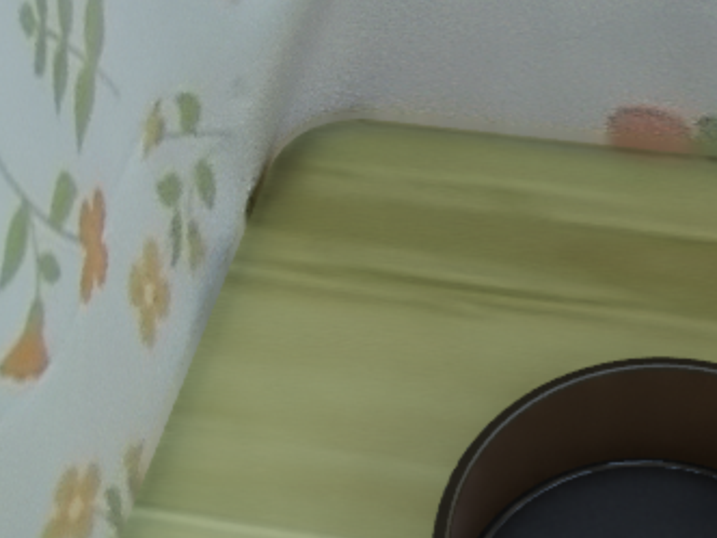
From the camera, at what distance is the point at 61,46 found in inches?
16.07

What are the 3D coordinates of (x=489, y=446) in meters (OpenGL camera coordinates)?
(0.035, -0.047, -0.433)

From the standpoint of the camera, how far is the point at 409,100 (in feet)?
1.901

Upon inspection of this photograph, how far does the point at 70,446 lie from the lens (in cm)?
43.7

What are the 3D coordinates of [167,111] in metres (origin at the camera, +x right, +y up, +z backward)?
(-0.057, 0.047, -0.486)

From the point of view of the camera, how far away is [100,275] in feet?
1.452

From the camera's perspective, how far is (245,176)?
0.548 metres

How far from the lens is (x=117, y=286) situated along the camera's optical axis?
465 millimetres

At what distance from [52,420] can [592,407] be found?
148mm

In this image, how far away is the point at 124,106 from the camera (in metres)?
0.455

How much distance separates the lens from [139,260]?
1.585ft
